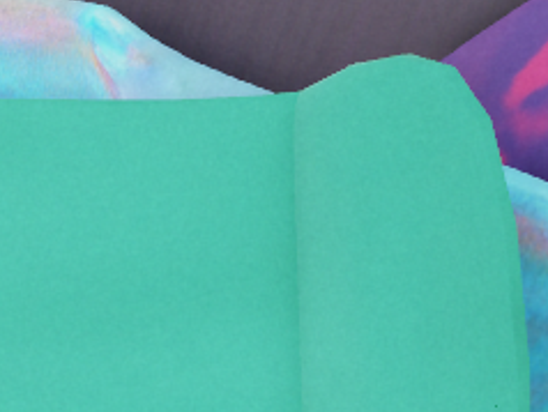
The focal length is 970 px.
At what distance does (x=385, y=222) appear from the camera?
20.6 cm

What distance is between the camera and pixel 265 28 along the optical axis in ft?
1.054

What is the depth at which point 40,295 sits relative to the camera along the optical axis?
334mm

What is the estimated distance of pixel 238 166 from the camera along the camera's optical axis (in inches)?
11.04

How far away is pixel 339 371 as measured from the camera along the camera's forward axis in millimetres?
229

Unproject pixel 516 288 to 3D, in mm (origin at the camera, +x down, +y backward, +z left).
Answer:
(14, -161, -41)

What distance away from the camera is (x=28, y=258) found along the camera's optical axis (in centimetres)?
33.9

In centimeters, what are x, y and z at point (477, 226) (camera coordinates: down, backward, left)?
(0.4, -17.2, -3.6)

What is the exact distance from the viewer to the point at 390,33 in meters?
0.290

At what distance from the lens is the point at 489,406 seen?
166 mm

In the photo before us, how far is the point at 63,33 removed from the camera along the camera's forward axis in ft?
1.133

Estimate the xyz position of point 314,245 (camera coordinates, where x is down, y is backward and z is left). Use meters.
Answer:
(0.010, -0.249, -0.010)
